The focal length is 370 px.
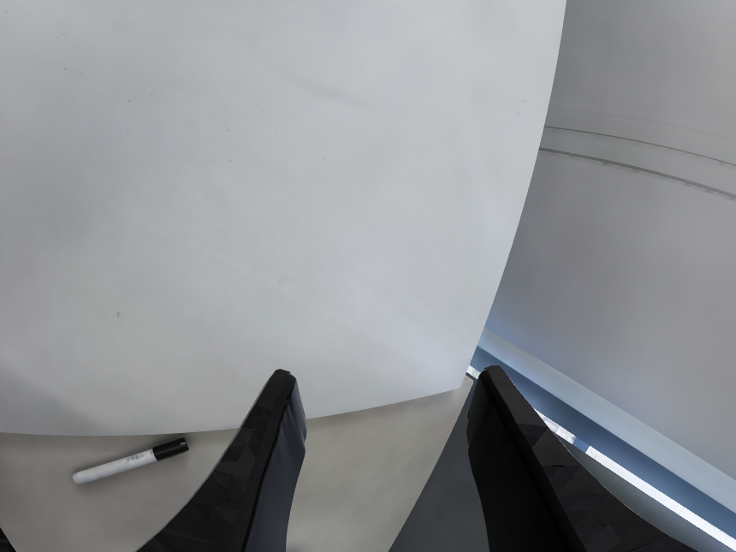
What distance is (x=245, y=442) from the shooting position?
0.208 feet

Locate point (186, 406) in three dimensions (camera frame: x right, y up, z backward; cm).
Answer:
(-17.4, -12.5, -30.9)

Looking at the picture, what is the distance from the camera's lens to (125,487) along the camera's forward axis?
0.997ft

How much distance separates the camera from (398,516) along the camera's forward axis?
67.9cm

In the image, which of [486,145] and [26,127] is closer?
[26,127]

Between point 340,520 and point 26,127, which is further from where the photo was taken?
point 340,520

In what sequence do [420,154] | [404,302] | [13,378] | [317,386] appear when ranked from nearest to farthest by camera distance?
[13,378] → [420,154] → [317,386] → [404,302]

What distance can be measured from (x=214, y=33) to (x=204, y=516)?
0.29m

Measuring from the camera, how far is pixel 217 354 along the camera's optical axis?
31.2 cm

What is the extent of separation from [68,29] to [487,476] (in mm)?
330

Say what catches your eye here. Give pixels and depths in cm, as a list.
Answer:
- marker pen (169, 446): 31.2 cm

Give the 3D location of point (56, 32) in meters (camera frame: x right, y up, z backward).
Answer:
(-0.215, 0.168, -0.147)

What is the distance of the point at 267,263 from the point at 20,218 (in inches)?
8.34

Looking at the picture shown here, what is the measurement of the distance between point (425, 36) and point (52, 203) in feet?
1.19

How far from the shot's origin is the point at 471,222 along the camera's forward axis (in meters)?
0.44

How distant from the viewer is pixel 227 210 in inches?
10.82

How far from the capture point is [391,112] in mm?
326

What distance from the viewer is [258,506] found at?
0.05 meters
